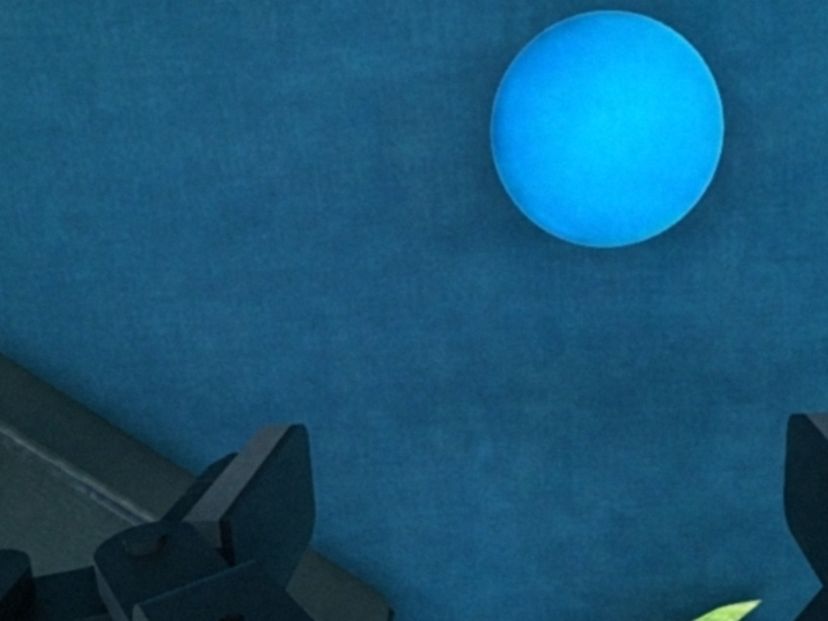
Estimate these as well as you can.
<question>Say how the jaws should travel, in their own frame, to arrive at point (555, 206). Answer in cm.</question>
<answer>0.3 cm right, 3.8 cm up, 7.3 cm forward.</answer>
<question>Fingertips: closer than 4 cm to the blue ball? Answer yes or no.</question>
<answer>No.</answer>
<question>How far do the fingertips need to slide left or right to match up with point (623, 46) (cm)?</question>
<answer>2.0 cm right.</answer>
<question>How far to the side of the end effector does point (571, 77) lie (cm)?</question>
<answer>0.7 cm right.</answer>
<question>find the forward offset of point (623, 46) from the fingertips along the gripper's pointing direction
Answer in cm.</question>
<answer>Approx. 7.1 cm.</answer>
